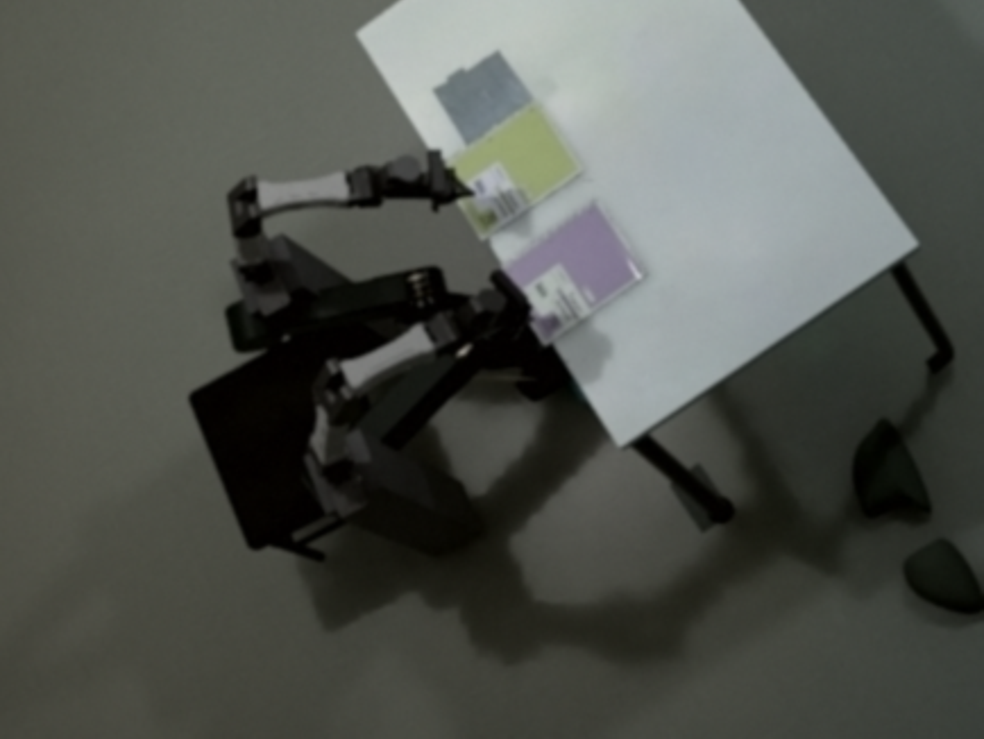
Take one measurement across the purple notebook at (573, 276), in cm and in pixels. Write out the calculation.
Real size ≈ 20.8 cm
Opposite edges: (543, 233), (597, 310)
Size in the image = √((597 - 543)² + (310 - 233)²) = 94 px
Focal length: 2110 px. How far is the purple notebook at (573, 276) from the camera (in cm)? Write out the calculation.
Distance = focal length × real size / size in the image = 2110 × 20.8 / 94 = 466.9 cm
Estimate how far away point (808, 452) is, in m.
4.903
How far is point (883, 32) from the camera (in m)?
5.088
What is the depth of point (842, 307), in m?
4.959
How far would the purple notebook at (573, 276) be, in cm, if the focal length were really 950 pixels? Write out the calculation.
Distance = focal length × real size / size in the image = 950 × 20.8 / 94 = 210.2 cm
